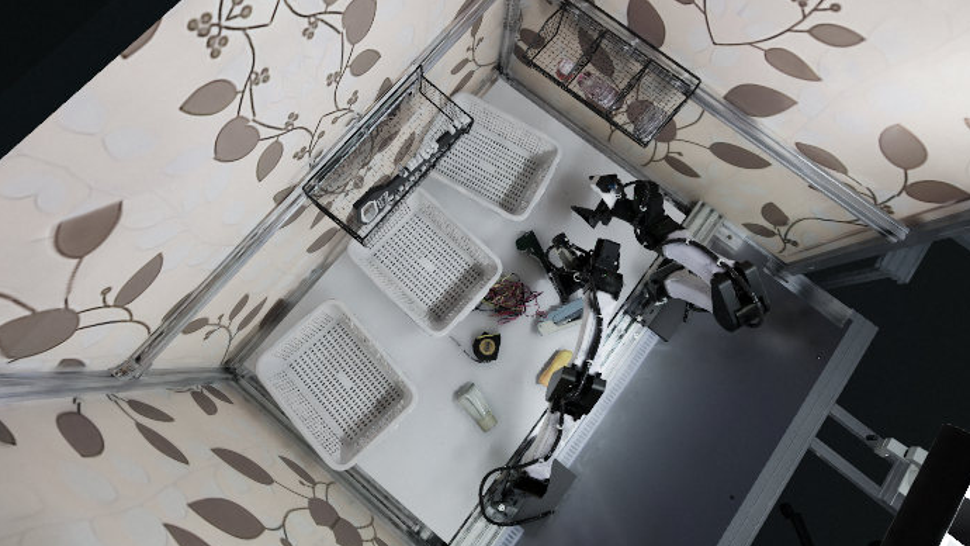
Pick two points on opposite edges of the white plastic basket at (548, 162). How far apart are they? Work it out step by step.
Real span ≈ 26.5 cm
Edge pixels: (468, 198), (513, 116)
Span in pixels = √((513 - 468)² + (198 - 116)²) = 94 px
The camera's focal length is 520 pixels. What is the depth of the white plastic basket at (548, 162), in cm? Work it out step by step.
Distance = focal length · real span / span in pixels = 520 · 26.5 / 94 = 146.6 cm
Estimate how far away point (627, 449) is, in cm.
136.3
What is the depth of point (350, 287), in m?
1.43
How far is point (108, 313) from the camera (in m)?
0.83
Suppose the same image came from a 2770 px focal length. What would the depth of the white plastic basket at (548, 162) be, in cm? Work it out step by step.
Distance = focal length · real span / span in pixels = 2770 · 26.5 / 94 = 780.9 cm
